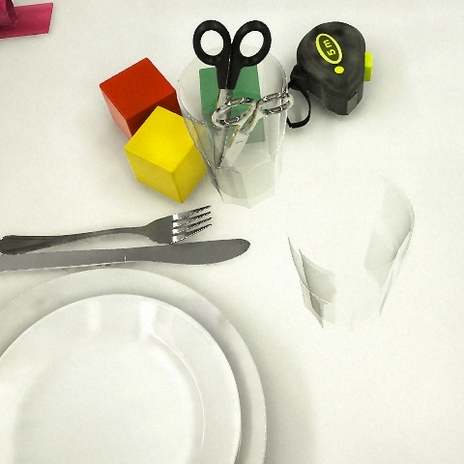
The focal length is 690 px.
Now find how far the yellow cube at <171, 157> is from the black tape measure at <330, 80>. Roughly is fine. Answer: 15cm
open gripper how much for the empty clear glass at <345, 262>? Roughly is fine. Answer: 7cm
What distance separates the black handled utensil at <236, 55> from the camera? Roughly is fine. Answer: 48cm
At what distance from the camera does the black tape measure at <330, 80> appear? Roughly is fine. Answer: 58cm
